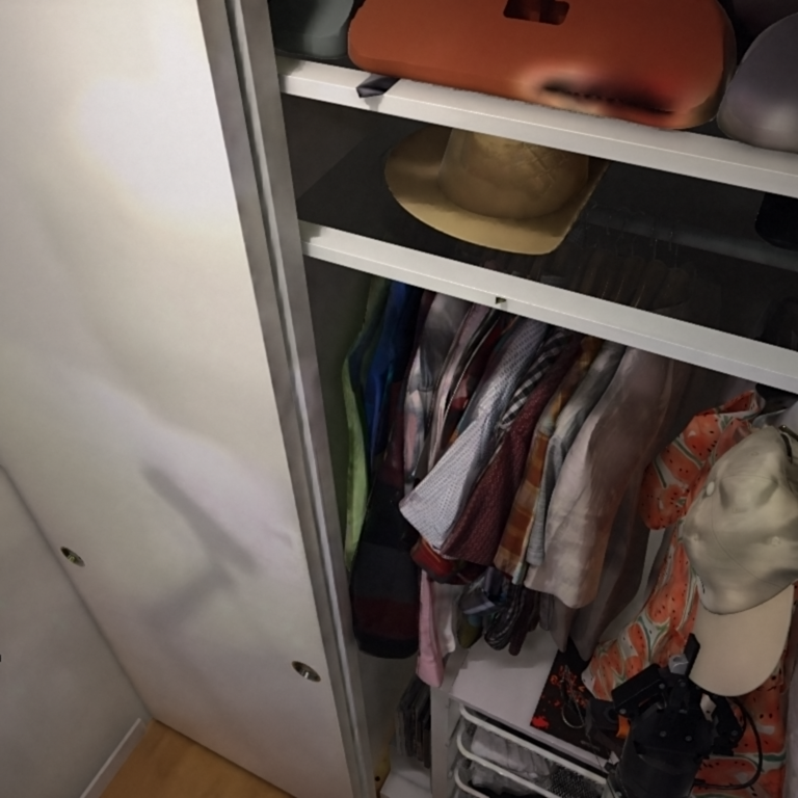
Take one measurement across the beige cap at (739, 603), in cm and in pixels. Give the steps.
Real size ≈ 22.8 cm
Edge pixels: (739, 441), (739, 695)
Apparent size = 695 - 441 = 254 px
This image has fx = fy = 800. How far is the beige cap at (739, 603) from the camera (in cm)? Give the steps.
Depth = focal length * real size / apparent size = 800 * 22.8 / 254 = 71.8 cm
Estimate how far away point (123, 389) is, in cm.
112.6
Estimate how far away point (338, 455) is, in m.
1.32
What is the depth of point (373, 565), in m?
1.34
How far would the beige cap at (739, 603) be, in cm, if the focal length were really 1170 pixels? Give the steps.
Depth = focal length * real size / apparent size = 1170 * 22.8 / 254 = 105.0 cm
